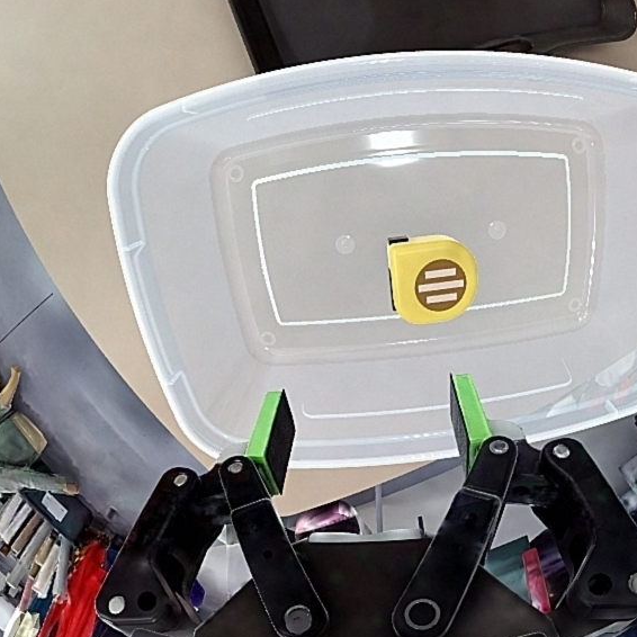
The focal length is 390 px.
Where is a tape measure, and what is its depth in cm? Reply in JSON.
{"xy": [415, 283], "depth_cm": 24.7}
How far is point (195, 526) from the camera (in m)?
0.105
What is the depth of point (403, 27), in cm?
21.5
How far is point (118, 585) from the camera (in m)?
0.065
